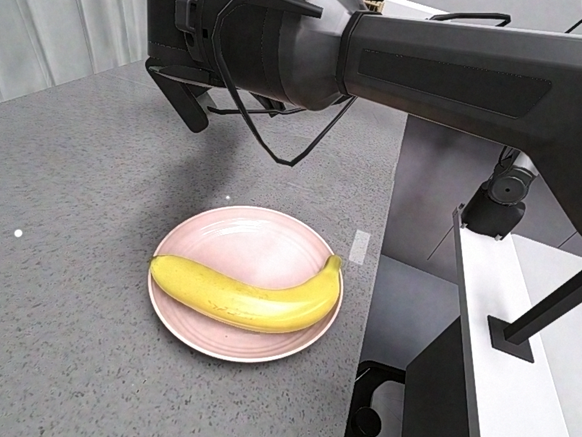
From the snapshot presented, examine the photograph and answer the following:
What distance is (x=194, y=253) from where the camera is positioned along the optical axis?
338mm

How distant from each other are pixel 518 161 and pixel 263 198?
1.489ft

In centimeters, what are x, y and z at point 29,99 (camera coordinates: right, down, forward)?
(-42.0, -18.9, 51.9)

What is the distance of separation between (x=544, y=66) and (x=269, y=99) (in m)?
0.276

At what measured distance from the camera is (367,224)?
1.445 ft

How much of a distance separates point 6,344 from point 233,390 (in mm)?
182

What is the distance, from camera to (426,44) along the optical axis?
0.362 feet

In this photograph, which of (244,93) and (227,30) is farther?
(244,93)

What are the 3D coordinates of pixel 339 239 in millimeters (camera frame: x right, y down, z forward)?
(64, 29, 406)

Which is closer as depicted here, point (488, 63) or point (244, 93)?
point (488, 63)

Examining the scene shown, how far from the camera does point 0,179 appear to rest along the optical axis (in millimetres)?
375

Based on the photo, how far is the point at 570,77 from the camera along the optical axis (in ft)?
0.290

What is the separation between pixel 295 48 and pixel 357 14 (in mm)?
27

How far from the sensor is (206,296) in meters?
0.260

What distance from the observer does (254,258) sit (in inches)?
13.74

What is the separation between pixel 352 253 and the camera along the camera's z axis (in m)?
0.392

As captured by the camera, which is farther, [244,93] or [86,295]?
[244,93]
